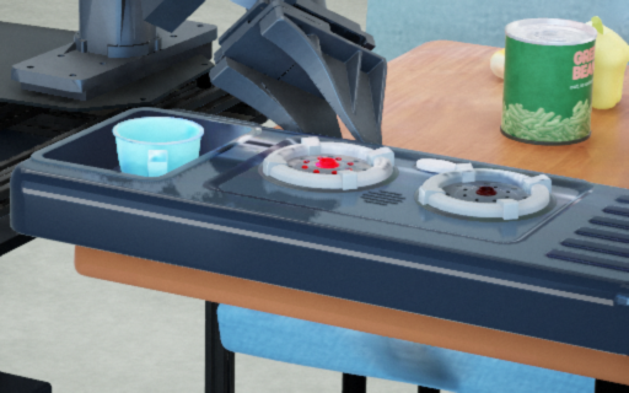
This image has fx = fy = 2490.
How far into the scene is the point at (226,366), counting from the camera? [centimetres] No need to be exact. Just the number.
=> 217
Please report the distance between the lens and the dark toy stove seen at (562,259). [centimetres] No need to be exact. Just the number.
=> 148
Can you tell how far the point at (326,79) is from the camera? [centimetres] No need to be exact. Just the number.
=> 170
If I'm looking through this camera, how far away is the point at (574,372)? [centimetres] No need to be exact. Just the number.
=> 148
